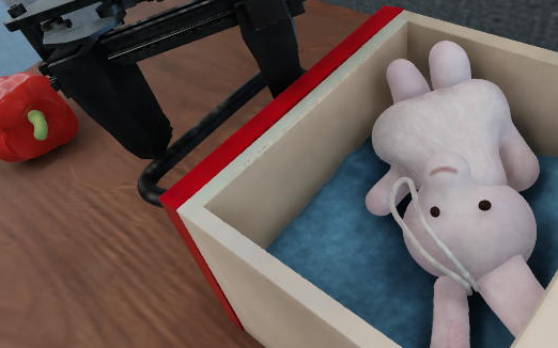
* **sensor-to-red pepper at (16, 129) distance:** 27.9 cm.
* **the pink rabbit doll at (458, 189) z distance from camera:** 13.6 cm.
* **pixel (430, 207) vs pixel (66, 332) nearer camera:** Pixel (430, 207).
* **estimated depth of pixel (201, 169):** 14.6 cm.
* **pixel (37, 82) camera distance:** 27.8 cm.
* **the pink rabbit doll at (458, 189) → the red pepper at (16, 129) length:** 25.0 cm.
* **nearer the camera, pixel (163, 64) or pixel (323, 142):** Pixel (323, 142).
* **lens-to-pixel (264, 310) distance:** 14.4 cm.
